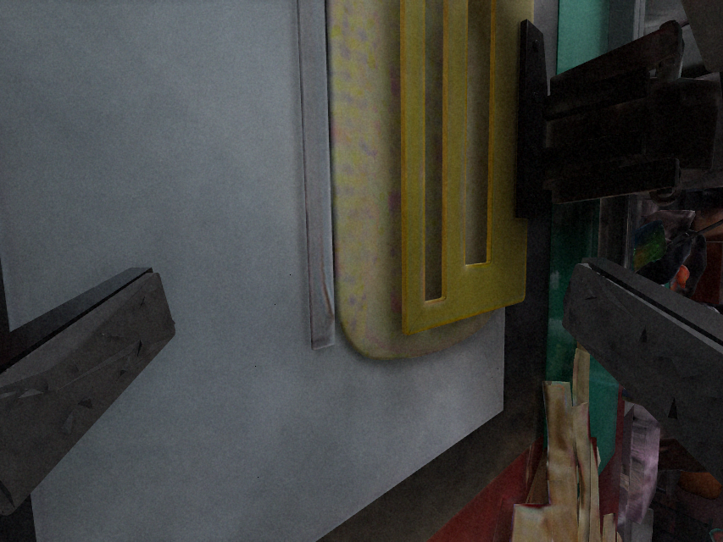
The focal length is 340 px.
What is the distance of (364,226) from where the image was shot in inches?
6.85

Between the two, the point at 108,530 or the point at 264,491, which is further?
the point at 264,491

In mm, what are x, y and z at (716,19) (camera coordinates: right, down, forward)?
(188, -133, 174)

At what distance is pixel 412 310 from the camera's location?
0.171 meters

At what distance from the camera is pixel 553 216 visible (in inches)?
13.19

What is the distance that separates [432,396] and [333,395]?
0.276 feet

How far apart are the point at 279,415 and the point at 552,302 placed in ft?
1.002

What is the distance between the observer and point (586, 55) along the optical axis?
1.195 feet

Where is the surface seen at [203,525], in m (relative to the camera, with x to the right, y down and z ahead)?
(-0.062, 0.101, 0.137)

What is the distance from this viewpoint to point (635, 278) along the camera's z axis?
59 millimetres

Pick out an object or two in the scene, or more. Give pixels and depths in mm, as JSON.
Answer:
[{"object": "beige fabric strip", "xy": [592, 537], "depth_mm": 302}]

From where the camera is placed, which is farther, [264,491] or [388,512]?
[388,512]

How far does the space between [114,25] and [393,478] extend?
0.809 feet

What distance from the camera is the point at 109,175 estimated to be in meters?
0.111

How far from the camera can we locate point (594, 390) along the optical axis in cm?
45.9

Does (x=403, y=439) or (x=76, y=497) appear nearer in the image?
(x=76, y=497)

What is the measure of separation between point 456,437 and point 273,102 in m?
0.244

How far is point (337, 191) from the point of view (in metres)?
0.163
